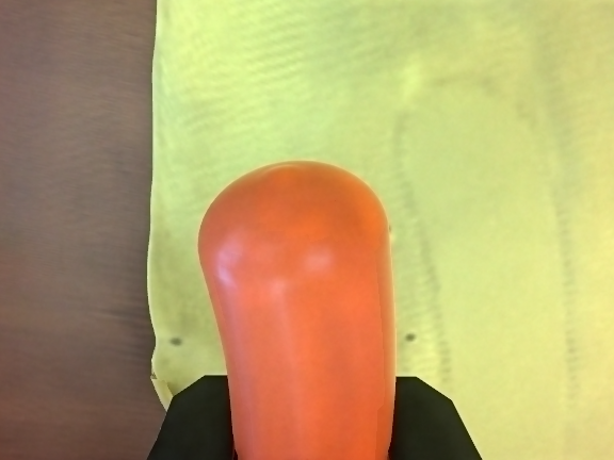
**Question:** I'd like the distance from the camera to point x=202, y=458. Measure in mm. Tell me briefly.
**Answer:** Along the camera's viewing axis, point x=202, y=458 is 106 mm out.

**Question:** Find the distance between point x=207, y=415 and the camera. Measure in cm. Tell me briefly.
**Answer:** The camera is separated from point x=207, y=415 by 11.4 cm.

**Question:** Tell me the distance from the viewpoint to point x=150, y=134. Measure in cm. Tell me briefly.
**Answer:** In camera coordinates, point x=150, y=134 has a depth of 14.9 cm.

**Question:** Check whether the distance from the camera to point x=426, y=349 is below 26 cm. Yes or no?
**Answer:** yes

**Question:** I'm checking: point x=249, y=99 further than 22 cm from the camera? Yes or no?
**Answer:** no

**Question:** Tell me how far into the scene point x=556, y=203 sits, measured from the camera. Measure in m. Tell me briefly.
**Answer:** Point x=556, y=203 has a depth from the camera of 0.155 m.

